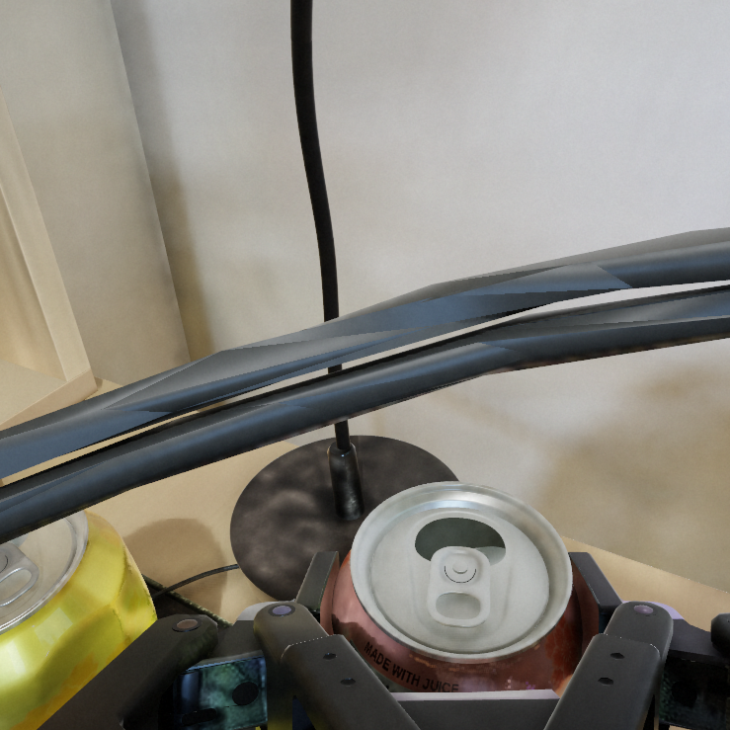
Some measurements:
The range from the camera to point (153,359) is 0.93 metres.
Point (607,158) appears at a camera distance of 0.56 metres.
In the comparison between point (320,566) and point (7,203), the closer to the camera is point (320,566).
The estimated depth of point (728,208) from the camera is 0.53 metres.
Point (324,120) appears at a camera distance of 0.69 metres.
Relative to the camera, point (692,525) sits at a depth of 0.70 metres.
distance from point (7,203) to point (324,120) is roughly 0.36 metres
